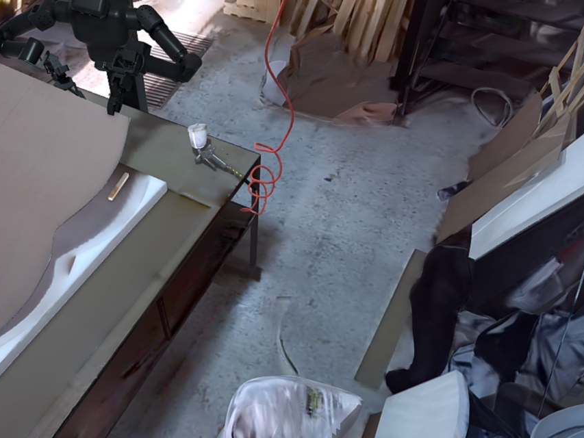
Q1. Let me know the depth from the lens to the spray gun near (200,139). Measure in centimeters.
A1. About 284 centimeters.

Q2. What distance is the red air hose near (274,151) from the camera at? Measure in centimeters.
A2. Approximately 192 centimeters.

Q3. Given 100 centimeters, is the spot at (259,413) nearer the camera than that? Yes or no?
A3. No

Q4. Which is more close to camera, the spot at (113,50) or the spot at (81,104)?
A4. Should be the spot at (81,104).

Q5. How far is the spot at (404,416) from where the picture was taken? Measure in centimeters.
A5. 270 centimeters, roughly.

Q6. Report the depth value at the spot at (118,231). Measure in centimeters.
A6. Looks like 254 centimeters.

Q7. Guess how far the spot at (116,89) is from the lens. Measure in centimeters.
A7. I'd estimate 245 centimeters.

